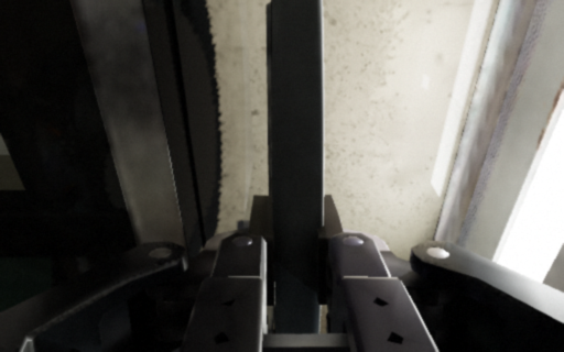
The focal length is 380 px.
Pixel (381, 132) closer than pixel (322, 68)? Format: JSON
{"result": false}
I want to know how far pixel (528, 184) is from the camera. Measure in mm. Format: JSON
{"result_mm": 470}
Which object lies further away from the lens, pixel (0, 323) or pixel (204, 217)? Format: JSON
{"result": "pixel (204, 217)"}
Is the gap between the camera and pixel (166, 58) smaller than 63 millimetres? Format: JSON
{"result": false}
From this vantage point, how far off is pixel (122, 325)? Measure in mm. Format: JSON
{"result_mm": 87}
